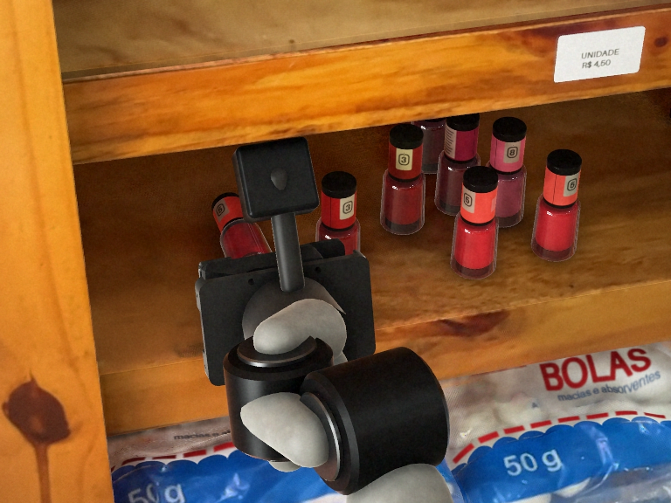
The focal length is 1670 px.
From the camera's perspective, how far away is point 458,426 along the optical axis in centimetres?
118.0

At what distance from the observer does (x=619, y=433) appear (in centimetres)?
117.6

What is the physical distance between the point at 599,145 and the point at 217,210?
286mm

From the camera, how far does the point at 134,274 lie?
107.6 cm

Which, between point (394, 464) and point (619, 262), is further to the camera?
point (619, 262)

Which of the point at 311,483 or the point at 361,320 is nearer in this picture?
the point at 361,320

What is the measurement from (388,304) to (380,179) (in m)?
0.130

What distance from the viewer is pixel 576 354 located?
3.611ft

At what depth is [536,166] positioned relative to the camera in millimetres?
1173

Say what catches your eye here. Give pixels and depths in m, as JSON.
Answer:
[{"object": "dark red nail polish bottle", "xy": [411, 212], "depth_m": 1.099}, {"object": "coral red nail polish bottle", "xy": [480, 247], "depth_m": 1.059}]

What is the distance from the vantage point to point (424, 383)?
2.721 ft

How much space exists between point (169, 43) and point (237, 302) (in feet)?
0.525

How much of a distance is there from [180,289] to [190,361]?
0.066m

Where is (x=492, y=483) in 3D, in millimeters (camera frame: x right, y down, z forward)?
(108, 160, 1155)

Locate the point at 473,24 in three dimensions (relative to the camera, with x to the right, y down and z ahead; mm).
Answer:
(76, -125, 921)

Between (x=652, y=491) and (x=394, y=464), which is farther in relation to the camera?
(x=652, y=491)

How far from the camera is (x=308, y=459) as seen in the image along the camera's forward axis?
823 millimetres

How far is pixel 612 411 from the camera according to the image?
118.7cm
